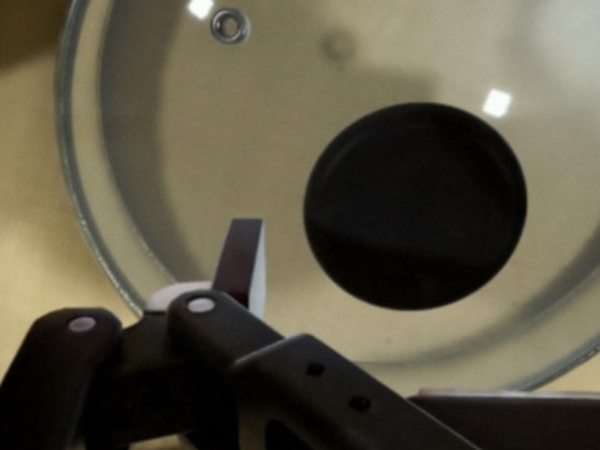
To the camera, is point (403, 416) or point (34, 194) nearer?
point (403, 416)

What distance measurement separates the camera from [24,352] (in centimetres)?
10.3

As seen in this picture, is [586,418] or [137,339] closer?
[586,418]

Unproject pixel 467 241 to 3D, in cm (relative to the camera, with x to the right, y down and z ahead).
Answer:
(4.1, 0.4, 16.6)

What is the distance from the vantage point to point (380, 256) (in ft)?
0.552

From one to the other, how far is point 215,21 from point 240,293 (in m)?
0.087

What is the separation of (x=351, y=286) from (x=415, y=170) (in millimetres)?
33

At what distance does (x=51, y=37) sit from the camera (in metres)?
0.228

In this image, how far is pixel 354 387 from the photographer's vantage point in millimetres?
88

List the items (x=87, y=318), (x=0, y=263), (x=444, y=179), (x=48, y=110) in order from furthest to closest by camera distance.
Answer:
(x=0, y=263) > (x=48, y=110) > (x=444, y=179) > (x=87, y=318)

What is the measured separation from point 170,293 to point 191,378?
21mm

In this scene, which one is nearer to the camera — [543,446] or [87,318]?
[543,446]

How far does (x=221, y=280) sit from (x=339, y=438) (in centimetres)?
5.3

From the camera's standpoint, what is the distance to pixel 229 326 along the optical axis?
108 millimetres

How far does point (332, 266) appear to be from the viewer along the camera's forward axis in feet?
0.553

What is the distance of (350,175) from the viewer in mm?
159

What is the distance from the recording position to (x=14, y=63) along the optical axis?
232 millimetres

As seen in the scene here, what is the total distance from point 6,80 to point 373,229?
5.67 inches

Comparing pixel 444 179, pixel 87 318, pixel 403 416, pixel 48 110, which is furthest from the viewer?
pixel 48 110

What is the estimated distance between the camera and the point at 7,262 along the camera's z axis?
0.262 metres

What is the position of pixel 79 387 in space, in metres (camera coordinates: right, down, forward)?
(-0.030, 0.022, 0.096)

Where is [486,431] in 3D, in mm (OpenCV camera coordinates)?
(25, 27, 91)

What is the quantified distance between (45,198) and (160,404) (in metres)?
0.156
